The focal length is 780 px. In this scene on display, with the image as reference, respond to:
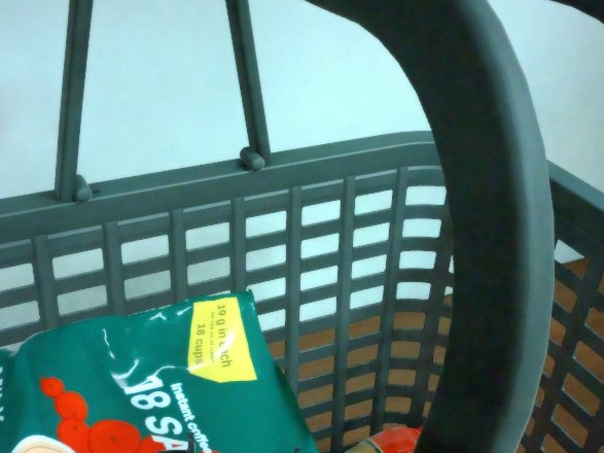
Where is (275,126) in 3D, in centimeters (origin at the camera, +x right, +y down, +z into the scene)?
(-2.1, -7.9, 61.4)

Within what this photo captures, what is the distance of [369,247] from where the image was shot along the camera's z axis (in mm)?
493

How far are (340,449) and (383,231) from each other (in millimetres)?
233

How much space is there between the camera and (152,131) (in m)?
0.57

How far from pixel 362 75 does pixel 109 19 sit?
0.21m

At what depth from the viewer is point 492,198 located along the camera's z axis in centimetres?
12.3

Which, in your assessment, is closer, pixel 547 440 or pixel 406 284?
pixel 547 440

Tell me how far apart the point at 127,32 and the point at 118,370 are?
0.835ft

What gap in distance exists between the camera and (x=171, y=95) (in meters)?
0.56

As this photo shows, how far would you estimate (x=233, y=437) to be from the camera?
0.37 m

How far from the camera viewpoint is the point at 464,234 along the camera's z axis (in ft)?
0.42

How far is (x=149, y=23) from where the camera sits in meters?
0.53

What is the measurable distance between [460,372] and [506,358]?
0.037ft

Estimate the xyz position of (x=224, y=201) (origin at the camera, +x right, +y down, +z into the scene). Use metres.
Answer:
(-0.043, -0.014, 0.432)

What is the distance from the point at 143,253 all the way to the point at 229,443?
10.98 inches

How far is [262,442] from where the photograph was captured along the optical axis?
374 mm

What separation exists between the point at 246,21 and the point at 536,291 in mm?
300

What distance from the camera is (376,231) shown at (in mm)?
719

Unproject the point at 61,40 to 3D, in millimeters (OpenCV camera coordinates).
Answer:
(-158, -122, 507)

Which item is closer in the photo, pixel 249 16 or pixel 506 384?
pixel 506 384

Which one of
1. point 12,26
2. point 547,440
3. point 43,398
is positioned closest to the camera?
point 43,398

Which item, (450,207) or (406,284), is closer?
(450,207)

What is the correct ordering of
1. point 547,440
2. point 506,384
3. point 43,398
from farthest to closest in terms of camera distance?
point 547,440, point 43,398, point 506,384
